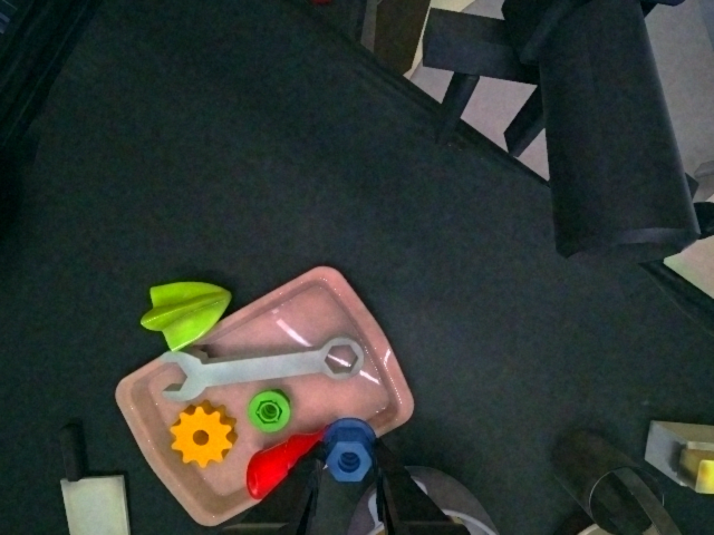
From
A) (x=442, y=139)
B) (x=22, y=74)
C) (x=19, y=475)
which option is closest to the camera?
(x=442, y=139)

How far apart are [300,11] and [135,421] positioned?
1.194 feet

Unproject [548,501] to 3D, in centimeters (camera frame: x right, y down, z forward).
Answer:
(17.4, 21.2, 19.4)

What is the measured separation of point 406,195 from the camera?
0.180m

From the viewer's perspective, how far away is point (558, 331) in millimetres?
186

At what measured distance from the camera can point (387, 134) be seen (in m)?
0.178

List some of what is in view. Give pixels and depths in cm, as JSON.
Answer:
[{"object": "green toy food", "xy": [176, 302], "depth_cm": 16.0}, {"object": "gear", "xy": [212, 419], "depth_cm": 17.8}, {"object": "small blue toy", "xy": [348, 467], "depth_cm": 12.6}, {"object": "light gray wrench", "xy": [249, 363], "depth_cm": 17.0}, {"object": "white cleaver", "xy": [96, 514], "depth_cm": 19.2}, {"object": "small green toy", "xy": [266, 419], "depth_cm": 17.5}]

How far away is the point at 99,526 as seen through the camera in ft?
0.632

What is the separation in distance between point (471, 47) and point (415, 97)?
9.5 cm

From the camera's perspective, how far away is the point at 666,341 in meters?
0.186

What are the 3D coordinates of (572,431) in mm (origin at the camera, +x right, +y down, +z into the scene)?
(192, 147, 191)

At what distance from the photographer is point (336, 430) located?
5.21 inches

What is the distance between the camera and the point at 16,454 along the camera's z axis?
194mm

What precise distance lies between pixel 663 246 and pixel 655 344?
0.245 m

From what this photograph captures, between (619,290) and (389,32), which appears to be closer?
(619,290)

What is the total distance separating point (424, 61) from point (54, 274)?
32.2 cm

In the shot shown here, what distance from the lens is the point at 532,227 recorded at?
0.181 m

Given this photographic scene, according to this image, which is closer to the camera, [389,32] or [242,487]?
[242,487]
